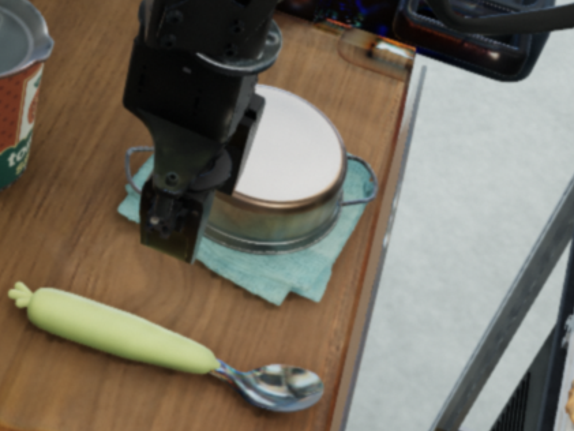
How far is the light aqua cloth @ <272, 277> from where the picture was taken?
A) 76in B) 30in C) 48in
B)

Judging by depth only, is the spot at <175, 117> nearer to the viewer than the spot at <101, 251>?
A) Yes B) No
A)

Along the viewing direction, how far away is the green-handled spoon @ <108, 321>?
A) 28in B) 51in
A)

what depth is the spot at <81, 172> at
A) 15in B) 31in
B)

